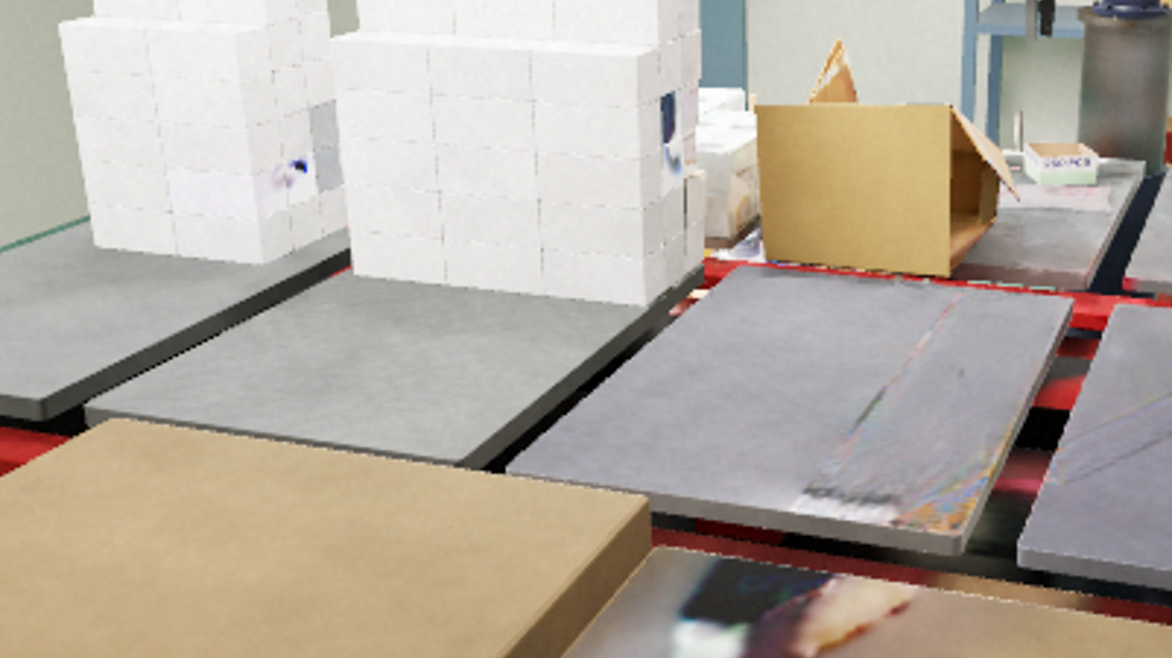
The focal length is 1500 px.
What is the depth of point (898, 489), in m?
1.38
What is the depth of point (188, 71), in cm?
195.0
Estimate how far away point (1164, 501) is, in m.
1.36
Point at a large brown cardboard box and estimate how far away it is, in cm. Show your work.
Position in the image: (811, 185)
Edge pixels: (760, 192), (1016, 189)
Apparent span = √((1016 − 760)² + (192 − 189)²) = 256 px
Physical span ≈ 36.1 cm
Distance from the camera = focal length × physical span ÷ apparent span = 1500 × 36.1 ÷ 256 = 211.5 cm
